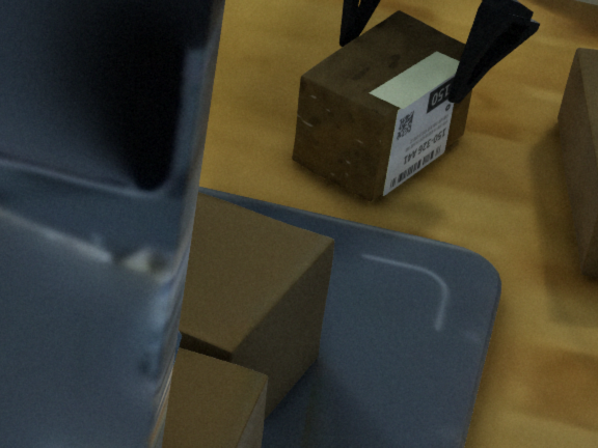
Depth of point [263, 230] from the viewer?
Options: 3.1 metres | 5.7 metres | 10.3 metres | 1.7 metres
1.7 metres
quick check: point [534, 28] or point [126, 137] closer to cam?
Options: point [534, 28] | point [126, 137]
point [126, 137]
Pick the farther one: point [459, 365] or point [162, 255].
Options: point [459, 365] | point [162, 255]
point [459, 365]
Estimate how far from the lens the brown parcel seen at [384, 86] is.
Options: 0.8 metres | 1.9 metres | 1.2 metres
1.9 metres
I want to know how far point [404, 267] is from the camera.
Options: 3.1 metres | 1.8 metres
1.8 metres
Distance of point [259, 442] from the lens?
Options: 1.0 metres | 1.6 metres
1.6 metres
